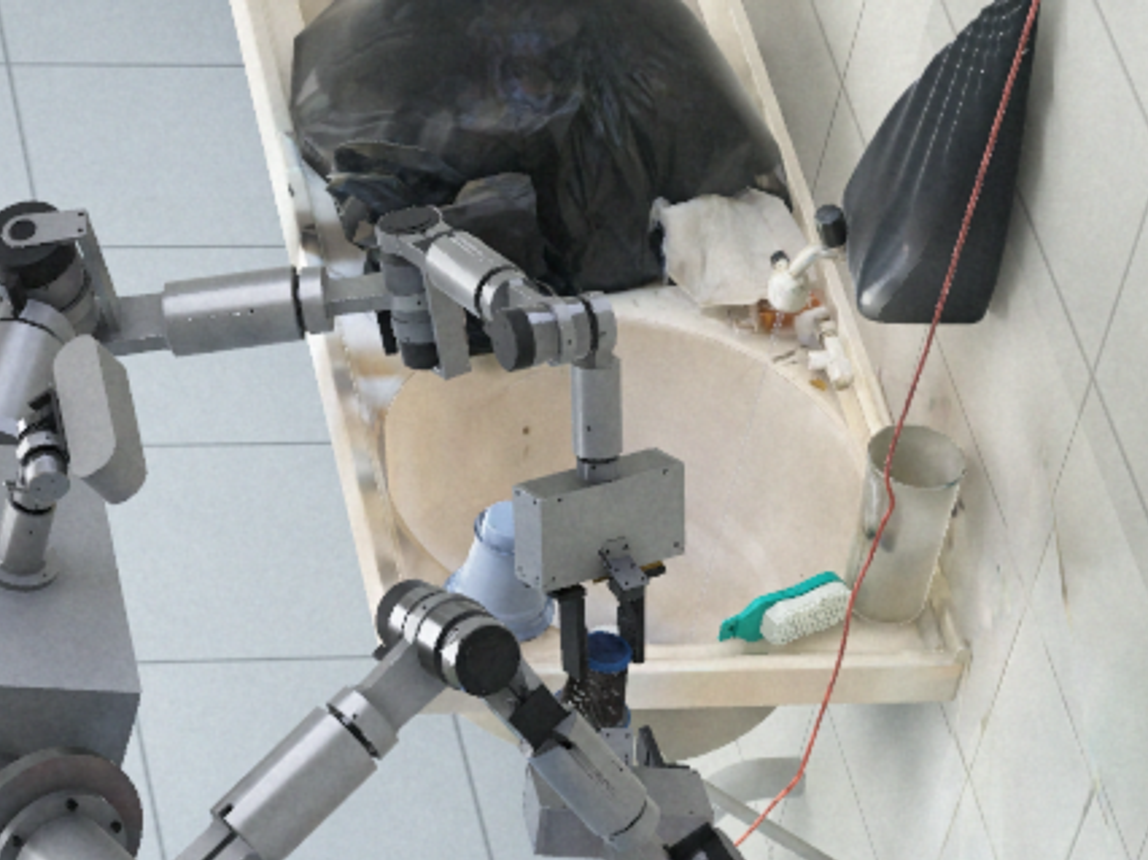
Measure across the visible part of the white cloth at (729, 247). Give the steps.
True span: about 13.8 cm
Endpoints: (666, 255), (805, 238)
Span in the image = sqrt((805 - 666)^2 + (255 - 238)^2) = 140 px
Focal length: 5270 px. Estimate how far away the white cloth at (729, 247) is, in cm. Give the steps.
Distance = focal length * true span / span in the image = 5270 * 13.8 / 140 = 519.5 cm
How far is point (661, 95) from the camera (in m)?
5.099
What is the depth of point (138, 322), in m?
4.565
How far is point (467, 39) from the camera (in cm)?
508.8
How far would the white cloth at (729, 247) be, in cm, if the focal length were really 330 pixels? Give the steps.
Distance = focal length * true span / span in the image = 330 * 13.8 / 140 = 32.5 cm
